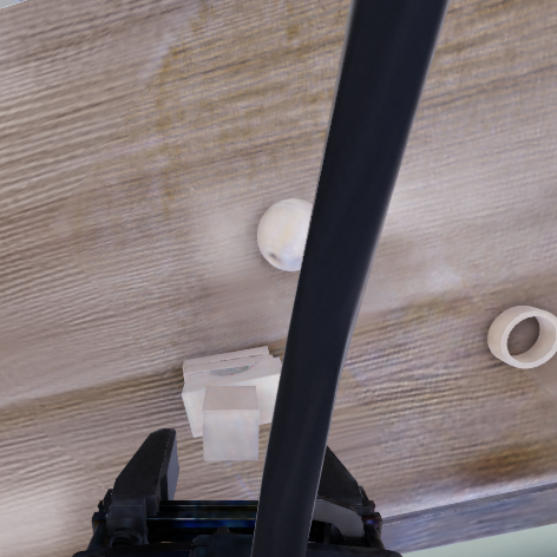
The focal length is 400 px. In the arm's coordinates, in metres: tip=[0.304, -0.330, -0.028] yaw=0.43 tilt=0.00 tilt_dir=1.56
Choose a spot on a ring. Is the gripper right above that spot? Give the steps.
Ring: at (545, 352)
Where the gripper would land: (234, 431)
Gap right in the image ≈ 0.215 m
Gap up in the image ≈ 0.017 m
Image right, in the arm's axes = (cos(yaw), sin(yaw)) = (cos(0.43), sin(0.43)) = (0.909, 0.417)
Image up, in the arm's axes = (-sin(yaw), cos(yaw)) = (-0.417, 0.909)
Move = gap right · image right + gap up · image up = 0.215 · (0.909, 0.417) + 0.017 · (-0.417, 0.909) = (0.188, 0.105) m
Goal = tip + move = (0.304, -0.330) + (0.188, 0.105) = (0.492, -0.225) m
Distance to move = √(0.188² + 0.105²) = 0.215 m
Lined up (within 0.02 m)? 0.215 ≥ 0.02, so no
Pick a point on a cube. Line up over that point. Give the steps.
Cube: at (229, 413)
Where the gripper would land: (234, 431)
Gap right in the image ≈ -0.002 m
Gap up in the image ≈ 0.010 m
Image right, in the arm's axes = (cos(yaw), sin(yaw)) = (cos(0.43), sin(0.43)) = (0.909, 0.417)
Image up, in the arm's axes = (-sin(yaw), cos(yaw)) = (-0.417, 0.909)
Move = gap right · image right + gap up · image up = -0.002 · (0.909, 0.417) + 0.010 · (-0.417, 0.909) = (-0.006, 0.008) m
Goal = tip + move = (0.304, -0.330) + (-0.006, 0.008) = (0.298, -0.322) m
Distance to move = √((-0.006)² + 0.008²) = 0.010 m
Lined up before moving (within 0.02 m)? 0.010 < 0.02, so yes
